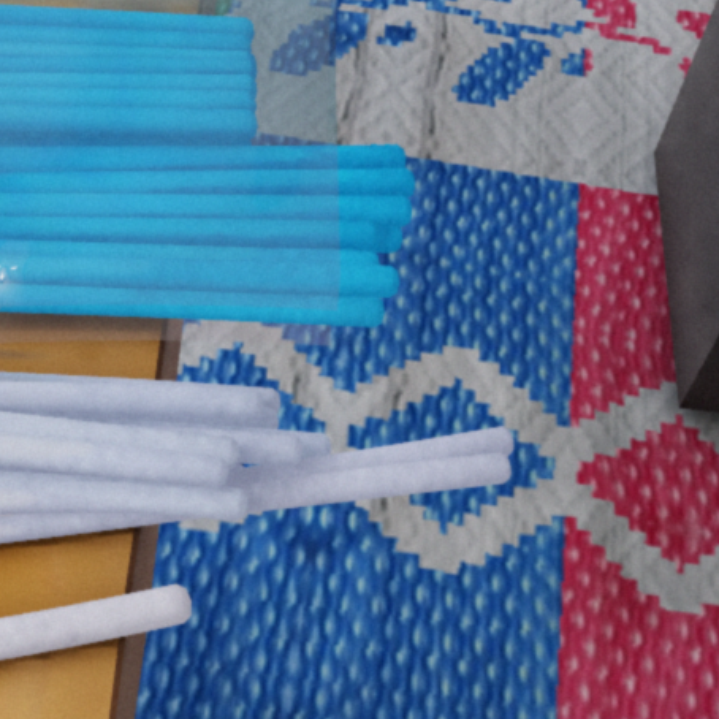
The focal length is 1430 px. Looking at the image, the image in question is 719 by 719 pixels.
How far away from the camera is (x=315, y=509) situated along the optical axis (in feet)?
1.781

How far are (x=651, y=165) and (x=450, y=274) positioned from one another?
4.71 inches

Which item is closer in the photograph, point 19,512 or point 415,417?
point 19,512

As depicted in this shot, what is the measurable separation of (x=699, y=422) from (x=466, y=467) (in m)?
0.351

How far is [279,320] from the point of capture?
266 millimetres

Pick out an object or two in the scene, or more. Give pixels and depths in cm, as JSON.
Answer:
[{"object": "blue pipe cleaner", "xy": [363, 274], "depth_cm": 26.5}]

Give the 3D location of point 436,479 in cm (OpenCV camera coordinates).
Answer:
(1.3, 2.1, 25.3)

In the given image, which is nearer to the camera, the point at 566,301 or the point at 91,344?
the point at 91,344

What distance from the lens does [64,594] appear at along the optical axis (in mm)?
237

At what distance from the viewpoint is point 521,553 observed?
1.782 feet

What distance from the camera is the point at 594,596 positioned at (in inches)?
21.07

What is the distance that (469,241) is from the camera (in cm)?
62.2

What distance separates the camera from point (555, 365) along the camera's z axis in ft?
1.938

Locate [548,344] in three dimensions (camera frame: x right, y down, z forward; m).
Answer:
(0.078, -0.006, 0.596)

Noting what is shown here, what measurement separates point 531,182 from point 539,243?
0.035 meters

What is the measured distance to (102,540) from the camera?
0.799 feet

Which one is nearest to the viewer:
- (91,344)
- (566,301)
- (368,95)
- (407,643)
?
(91,344)

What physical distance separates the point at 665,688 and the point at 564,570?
5.3 cm
